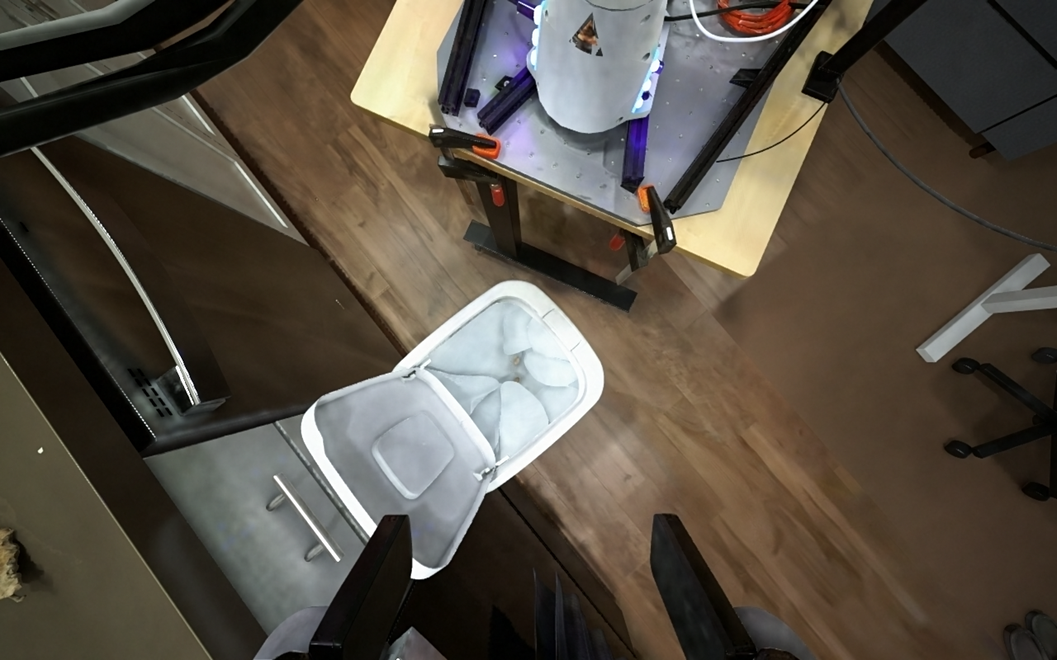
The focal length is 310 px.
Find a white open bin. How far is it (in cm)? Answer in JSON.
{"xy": [485, 365], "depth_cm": 88.2}
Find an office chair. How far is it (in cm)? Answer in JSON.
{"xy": [954, 449], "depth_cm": 111.8}
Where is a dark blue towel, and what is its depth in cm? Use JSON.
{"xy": [559, 611], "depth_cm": 54.9}
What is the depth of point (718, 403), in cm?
116.2
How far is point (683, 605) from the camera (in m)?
0.078
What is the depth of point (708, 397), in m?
1.164
